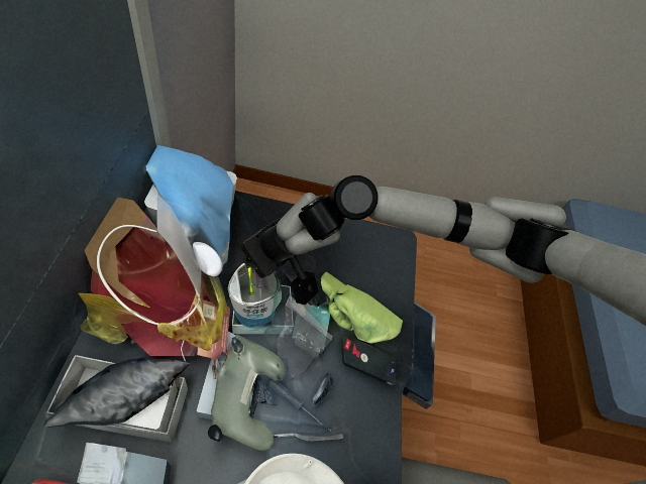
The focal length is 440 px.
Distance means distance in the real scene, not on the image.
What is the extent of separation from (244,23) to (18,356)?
49.38 inches

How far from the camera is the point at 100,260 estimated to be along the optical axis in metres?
0.80

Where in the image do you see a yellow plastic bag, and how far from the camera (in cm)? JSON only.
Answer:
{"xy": [200, 329], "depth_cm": 75.8}

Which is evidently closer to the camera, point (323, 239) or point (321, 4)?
point (323, 239)

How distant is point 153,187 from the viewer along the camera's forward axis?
3.217ft

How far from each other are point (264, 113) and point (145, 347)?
1.22 meters

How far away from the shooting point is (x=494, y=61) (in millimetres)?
1473

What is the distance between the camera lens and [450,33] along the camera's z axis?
142.5 cm

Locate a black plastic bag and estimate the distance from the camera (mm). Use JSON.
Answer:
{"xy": [126, 380], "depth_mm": 742}

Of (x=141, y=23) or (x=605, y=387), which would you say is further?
(x=605, y=387)

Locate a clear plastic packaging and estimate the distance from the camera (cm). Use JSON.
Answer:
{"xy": [297, 342], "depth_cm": 85.3}

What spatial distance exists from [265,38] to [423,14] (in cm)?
53.5

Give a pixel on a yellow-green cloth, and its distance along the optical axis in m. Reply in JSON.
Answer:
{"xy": [366, 329], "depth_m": 0.924}

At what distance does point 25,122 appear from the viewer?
581mm

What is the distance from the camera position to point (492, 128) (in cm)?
168.5

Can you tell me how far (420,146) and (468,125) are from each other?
0.21 metres

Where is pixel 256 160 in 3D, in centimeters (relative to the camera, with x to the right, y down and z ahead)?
(-30.2, -37.2, 202.5)

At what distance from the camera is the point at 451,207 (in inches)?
25.34

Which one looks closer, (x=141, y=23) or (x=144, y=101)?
(x=141, y=23)

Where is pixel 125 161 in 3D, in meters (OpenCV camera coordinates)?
(-0.400, -0.163, 0.897)

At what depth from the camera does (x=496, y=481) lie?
134.7 centimetres

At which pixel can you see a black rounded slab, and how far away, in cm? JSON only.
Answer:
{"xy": [384, 366], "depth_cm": 90.0}
